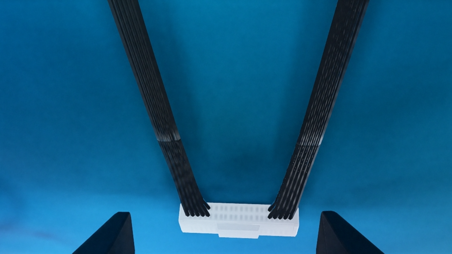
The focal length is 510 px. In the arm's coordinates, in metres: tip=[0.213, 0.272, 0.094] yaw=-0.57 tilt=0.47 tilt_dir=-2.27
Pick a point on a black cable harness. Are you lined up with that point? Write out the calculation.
Black cable harness: at (194, 201)
Going straight down, the gripper lands at: (228, 189)
Error right in the picture ≈ -0.008 m
Error up in the picture ≈ 0.001 m
Picture right, in the arm's axes = (cos(yaw), sin(yaw)) = (cos(-0.57), sin(-0.57)) = (0.842, -0.540)
Picture up, in the arm's axes = (-sin(yaw), cos(yaw)) = (0.540, 0.842)
Move = error right × picture right + error up × picture up = -0.008 × (0.842, -0.540) + 0.001 × (0.540, 0.842) = (-0.006, 0.005) m
New position = tip + move = (0.213, 0.272) + (-0.006, 0.005) = (0.207, 0.277) m
Distance to move = √((-0.006)² + 0.005²) = 0.008 m
Lined up (within 0.02 m)? 0.008 < 0.02, so yes
